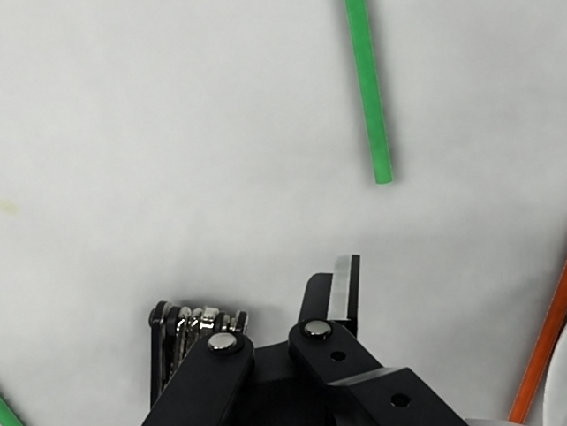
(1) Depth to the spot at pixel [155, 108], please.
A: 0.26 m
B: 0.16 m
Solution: A
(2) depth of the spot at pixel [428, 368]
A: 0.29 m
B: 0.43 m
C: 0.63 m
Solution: A
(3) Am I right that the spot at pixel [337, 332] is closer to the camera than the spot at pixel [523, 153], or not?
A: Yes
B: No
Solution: A
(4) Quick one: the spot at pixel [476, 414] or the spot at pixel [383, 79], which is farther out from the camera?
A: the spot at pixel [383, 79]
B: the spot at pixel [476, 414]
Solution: B
